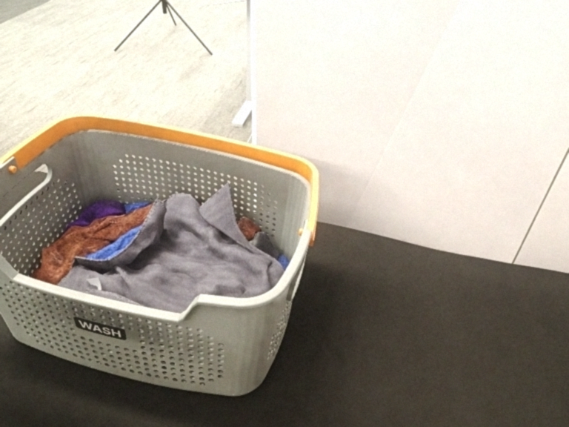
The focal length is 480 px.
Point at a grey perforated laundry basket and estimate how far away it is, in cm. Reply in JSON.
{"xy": [97, 151], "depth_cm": 68.7}
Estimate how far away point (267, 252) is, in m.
0.683
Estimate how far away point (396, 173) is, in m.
0.746
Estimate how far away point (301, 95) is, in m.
0.695
